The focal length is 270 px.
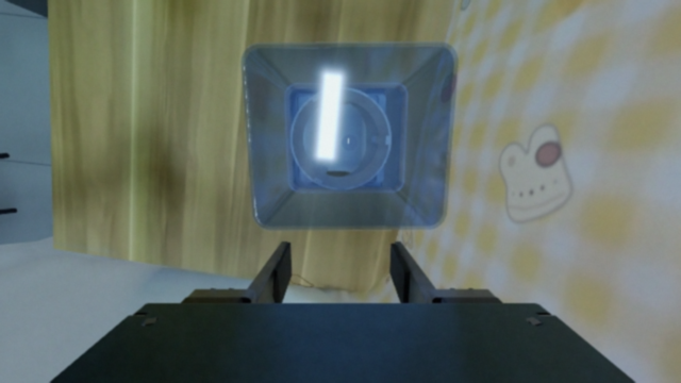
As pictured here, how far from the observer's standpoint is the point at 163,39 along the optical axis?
0.412 m

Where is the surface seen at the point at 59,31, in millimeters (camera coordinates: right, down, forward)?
(-432, -246, 410)

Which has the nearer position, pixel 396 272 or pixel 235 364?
pixel 235 364

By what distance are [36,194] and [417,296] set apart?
1.796 metres

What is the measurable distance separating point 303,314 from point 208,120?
1.404ft

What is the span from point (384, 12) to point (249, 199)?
367mm

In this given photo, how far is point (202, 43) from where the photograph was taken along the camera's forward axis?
0.413 meters

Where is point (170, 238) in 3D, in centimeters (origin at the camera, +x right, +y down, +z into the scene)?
(-30.3, 8.5, 47.7)

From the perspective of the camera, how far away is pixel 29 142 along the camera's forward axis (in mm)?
1175

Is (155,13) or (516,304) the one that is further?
(155,13)

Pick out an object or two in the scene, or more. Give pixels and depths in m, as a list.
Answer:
- clear blue box (369, 172): 0.142 m

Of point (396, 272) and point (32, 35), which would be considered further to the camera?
point (32, 35)

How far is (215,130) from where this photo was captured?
17.28 inches

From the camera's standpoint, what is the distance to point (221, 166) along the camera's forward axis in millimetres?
451

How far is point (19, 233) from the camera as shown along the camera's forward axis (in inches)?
49.61

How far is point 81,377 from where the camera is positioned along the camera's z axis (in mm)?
70

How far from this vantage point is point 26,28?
1083 mm

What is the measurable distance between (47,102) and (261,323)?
5.477 feet
